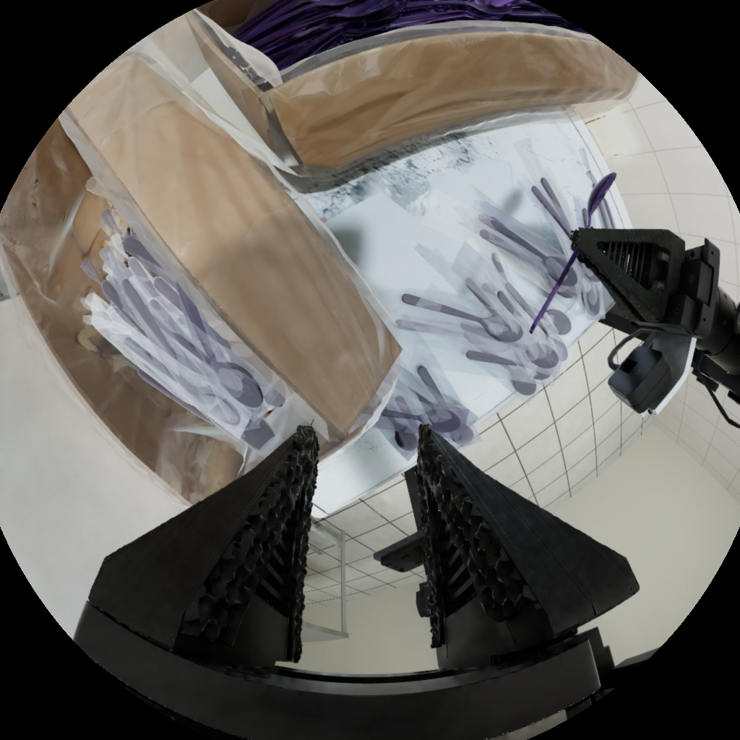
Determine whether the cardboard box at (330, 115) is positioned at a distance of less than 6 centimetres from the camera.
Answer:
No
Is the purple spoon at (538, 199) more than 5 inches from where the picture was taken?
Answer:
Yes
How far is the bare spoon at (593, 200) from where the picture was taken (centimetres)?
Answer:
Around 11.9 centimetres
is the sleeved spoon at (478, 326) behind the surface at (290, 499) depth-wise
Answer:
Yes
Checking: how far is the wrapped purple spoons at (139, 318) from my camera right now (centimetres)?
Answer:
Around 18.9 centimetres
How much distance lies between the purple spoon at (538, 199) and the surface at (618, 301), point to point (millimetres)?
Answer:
Around 188 millimetres
